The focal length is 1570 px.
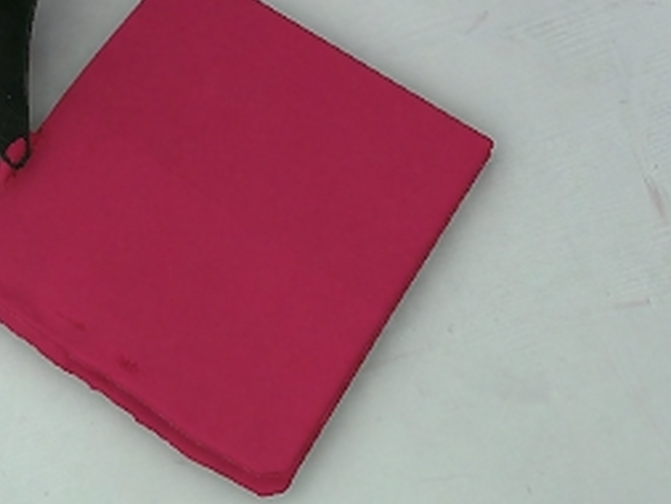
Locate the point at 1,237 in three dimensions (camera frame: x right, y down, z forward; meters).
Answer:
(-0.173, -0.008, 0.807)

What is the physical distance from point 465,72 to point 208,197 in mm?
166

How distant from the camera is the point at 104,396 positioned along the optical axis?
2.634 feet

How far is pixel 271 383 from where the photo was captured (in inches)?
30.84

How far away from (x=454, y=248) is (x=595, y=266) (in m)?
0.07

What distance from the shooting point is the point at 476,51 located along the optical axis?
2.886ft

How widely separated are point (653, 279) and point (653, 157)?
7.0 cm

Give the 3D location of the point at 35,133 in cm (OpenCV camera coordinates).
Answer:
(-15.7, -6.2, 81.9)

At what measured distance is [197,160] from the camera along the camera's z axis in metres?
0.82

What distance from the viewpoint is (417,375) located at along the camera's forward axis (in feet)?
2.66

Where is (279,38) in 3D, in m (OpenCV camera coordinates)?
(-0.030, -0.115, 0.853)

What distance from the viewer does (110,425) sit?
797 mm

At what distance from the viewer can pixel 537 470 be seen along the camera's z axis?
2.611 ft

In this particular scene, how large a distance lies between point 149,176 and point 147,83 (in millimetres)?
54

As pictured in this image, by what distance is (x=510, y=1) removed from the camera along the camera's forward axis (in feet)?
2.92

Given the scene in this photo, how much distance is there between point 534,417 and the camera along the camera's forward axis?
806 millimetres
